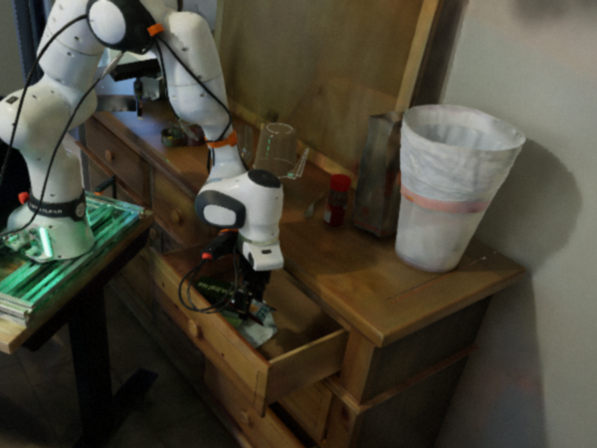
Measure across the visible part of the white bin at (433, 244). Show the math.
Actual size: about 16.3 cm
Edge pixels: (397, 229), (468, 242)
Size in the image = sqrt((468 - 397)^2 + (242 - 229)^2) = 72 px
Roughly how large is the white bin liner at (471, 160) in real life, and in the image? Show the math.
Actual size: about 22.8 cm
Edge pixels: (400, 150), (511, 167)
Size in the image = sqrt((511 - 400)^2 + (167 - 150)^2) = 112 px
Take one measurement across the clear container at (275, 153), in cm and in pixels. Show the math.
Actual size: about 14.3 cm
Edge pixels: (257, 145), (306, 156)
Size in the image = sqrt((306 - 257)^2 + (156 - 145)^2) = 50 px
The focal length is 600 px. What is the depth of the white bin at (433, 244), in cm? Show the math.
Depth = focal length * actual size / size in the image = 600 * 16.3 / 72 = 135.8 cm
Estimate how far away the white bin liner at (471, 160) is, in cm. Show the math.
Depth = focal length * actual size / size in the image = 600 * 22.8 / 112 = 122.1 cm
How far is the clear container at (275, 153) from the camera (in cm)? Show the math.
Depth = focal length * actual size / size in the image = 600 * 14.3 / 50 = 171.6 cm
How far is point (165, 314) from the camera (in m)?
2.258
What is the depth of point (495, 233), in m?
1.525
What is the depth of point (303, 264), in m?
1.384
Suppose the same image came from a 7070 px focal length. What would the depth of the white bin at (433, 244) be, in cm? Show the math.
Depth = focal length * actual size / size in the image = 7070 * 16.3 / 72 = 1600.6 cm
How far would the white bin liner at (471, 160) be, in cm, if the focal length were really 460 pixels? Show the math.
Depth = focal length * actual size / size in the image = 460 * 22.8 / 112 = 93.6 cm
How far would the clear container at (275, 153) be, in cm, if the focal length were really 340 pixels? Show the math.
Depth = focal length * actual size / size in the image = 340 * 14.3 / 50 = 97.2 cm
